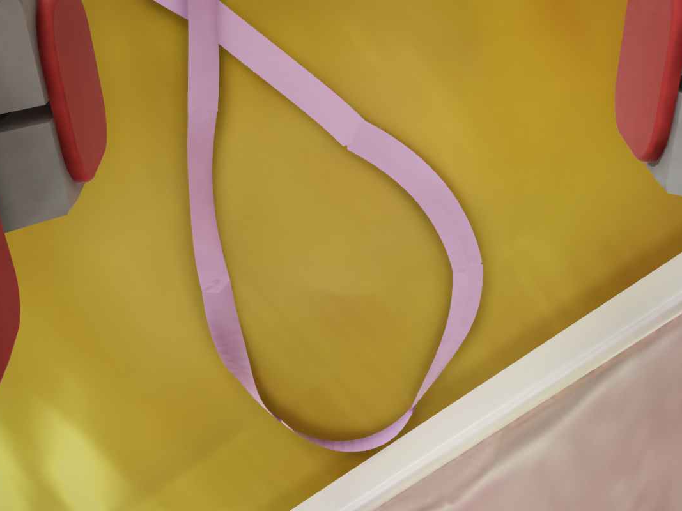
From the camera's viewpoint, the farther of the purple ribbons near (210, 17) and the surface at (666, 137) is the purple ribbons near (210, 17).
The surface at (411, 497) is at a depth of 23.2 cm.
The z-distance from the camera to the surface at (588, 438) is 22.5 cm.
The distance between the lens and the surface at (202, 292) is 22.3 cm.
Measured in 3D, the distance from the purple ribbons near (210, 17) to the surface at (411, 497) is 16.0 cm.
